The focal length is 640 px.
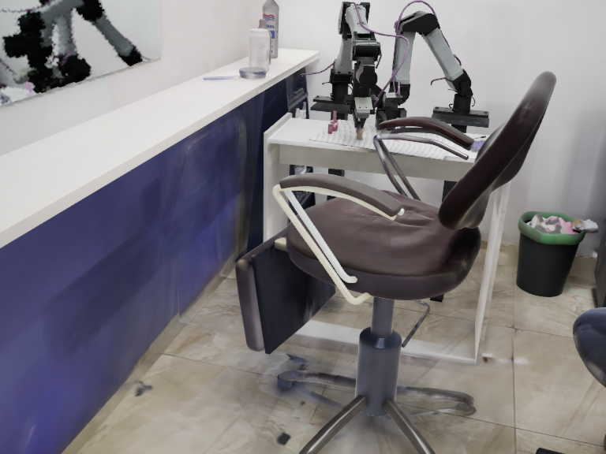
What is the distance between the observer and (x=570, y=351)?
7.749ft

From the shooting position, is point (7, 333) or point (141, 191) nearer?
point (7, 333)

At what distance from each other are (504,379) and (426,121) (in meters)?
0.95

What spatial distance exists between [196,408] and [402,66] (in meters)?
1.34

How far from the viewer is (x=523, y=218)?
109.09 inches

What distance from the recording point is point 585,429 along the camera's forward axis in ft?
6.48

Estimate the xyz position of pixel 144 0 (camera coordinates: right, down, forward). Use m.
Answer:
(-0.456, -0.654, 1.844)

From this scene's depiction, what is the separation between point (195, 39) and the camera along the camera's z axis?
220.3cm

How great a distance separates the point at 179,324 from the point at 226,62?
3.368ft

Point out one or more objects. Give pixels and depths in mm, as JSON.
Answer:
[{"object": "white round jar", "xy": [256, 57], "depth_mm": 2344}, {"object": "brown salon chair", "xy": [335, 236], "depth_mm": 1660}]

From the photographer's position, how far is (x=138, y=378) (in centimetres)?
212.2

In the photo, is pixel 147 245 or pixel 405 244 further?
pixel 147 245

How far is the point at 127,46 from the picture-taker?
1.79 metres

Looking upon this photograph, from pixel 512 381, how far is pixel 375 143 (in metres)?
0.95

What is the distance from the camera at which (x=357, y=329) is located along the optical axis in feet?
8.04

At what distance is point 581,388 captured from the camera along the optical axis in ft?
7.10

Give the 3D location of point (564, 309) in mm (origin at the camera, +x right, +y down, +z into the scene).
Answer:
(1084, 342, 2649)
